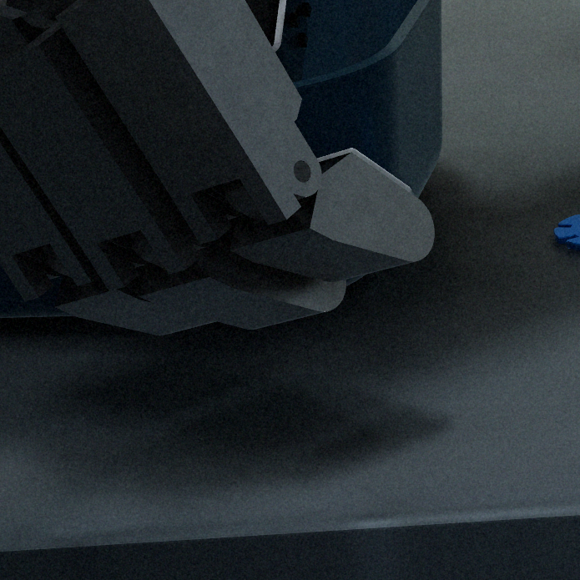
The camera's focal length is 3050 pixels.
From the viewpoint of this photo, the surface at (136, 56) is 668 mm away.
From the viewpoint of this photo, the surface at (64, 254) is 725 mm away.
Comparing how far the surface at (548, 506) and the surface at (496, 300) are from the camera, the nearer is the surface at (548, 506).
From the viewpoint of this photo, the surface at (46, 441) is 725 mm away.
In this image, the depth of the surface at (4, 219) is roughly 733 mm.
